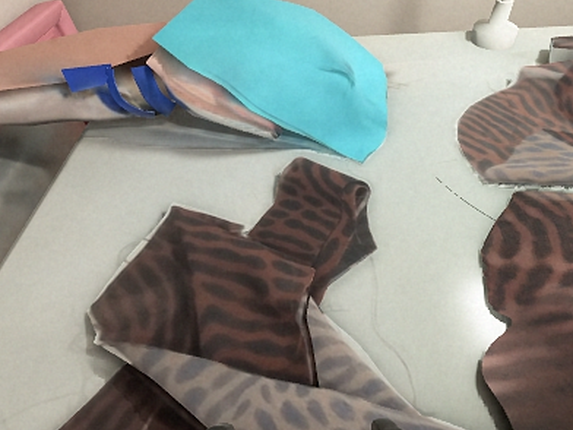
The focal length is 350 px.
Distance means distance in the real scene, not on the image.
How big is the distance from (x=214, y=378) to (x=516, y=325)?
14.8 cm

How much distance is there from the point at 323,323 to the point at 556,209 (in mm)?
154

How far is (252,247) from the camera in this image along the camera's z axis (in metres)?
0.209

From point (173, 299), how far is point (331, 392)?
0.314ft

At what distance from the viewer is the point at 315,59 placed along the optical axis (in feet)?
0.833

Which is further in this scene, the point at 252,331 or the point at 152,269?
the point at 152,269

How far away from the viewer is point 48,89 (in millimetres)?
290

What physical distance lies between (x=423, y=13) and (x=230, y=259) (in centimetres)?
48.2

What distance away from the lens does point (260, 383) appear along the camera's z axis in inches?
6.29

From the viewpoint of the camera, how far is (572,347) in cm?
14.9

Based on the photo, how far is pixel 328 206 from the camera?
228 millimetres

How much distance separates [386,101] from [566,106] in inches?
5.79

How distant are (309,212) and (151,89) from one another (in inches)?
5.83

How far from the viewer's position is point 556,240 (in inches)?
7.12

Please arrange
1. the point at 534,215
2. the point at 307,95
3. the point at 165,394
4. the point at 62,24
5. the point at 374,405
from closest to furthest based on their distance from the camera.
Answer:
the point at 374,405 → the point at 165,394 → the point at 534,215 → the point at 307,95 → the point at 62,24

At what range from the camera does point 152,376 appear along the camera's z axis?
0.167 metres

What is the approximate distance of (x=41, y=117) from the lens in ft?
0.967

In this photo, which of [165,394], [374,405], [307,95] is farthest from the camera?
[307,95]

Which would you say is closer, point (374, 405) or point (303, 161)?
point (374, 405)

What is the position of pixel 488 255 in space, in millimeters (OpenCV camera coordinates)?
(118, 23, 193)

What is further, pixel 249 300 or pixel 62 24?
pixel 62 24

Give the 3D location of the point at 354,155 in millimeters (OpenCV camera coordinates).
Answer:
(53, -44, 259)

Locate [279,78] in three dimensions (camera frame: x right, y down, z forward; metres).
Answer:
(-0.003, -0.098, 0.252)
